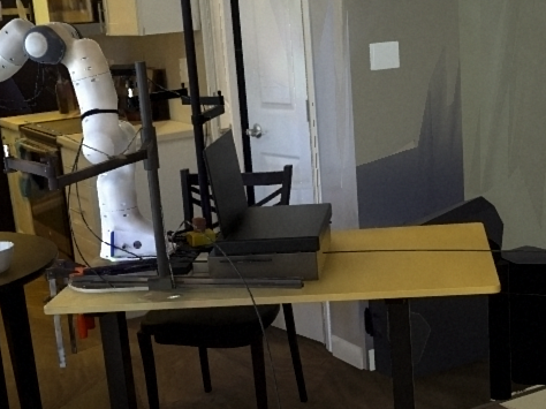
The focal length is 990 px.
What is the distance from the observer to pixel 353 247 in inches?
117.52

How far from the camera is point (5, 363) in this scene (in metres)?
4.45

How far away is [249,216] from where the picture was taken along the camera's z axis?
295.8cm

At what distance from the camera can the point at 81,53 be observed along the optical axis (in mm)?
2803

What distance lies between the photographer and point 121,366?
3.00 metres

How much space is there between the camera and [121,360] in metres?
2.99

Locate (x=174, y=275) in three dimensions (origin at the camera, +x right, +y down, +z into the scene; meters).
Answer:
(-0.269, 0.195, 2.710)

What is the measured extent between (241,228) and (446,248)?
600 millimetres

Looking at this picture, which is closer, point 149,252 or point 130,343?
point 149,252

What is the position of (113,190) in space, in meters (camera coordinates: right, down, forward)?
(-0.459, -0.039, 2.869)

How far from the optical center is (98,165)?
2257 millimetres

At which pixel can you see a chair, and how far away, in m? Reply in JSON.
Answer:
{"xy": [189, 327], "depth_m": 3.342}

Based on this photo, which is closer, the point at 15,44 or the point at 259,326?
the point at 15,44

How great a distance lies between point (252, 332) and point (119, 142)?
0.86m

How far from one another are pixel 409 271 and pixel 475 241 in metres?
0.34

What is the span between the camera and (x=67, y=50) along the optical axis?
280.7 centimetres

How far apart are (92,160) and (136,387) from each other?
151.9 cm

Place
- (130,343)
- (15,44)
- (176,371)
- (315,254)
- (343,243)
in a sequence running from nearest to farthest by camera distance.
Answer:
(315,254)
(15,44)
(343,243)
(176,371)
(130,343)
